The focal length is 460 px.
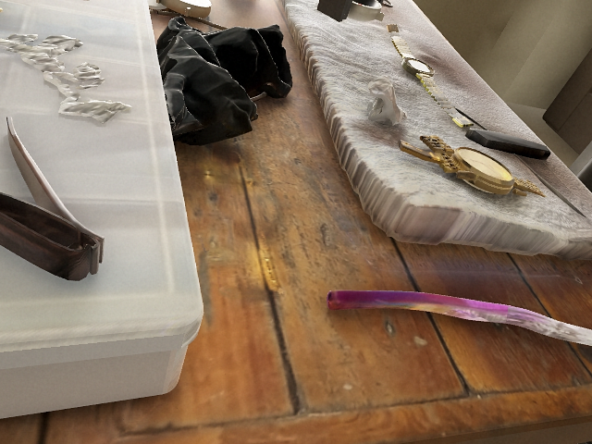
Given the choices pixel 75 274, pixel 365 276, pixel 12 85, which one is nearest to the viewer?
pixel 75 274

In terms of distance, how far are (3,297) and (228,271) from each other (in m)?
0.10

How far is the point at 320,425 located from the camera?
16.2cm

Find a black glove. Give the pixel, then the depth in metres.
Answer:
(204, 116), 0.243 metres

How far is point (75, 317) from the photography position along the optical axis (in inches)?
4.64

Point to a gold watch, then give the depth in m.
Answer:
(489, 173), 0.268 m

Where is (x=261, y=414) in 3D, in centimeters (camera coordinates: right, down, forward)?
(-1.2, 6.6, 15.9)

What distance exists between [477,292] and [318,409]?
0.12 metres

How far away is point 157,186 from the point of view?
16.2 cm

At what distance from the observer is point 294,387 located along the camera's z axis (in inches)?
6.69

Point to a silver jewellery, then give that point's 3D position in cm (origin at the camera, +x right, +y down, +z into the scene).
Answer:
(51,52), at (-10.5, -7.3, 20.1)

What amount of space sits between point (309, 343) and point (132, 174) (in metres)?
0.09

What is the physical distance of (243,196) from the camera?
0.24 meters

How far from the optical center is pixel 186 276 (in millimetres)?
137

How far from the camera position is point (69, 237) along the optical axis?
125 millimetres

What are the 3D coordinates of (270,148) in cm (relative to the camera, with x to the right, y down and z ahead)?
(-1.5, -4.5, 28.0)

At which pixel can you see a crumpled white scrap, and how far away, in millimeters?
(379, 89), 288 millimeters

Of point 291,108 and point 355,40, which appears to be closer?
point 291,108

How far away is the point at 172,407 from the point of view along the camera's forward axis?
152 mm

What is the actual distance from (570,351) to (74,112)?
249 mm

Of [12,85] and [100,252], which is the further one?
[12,85]
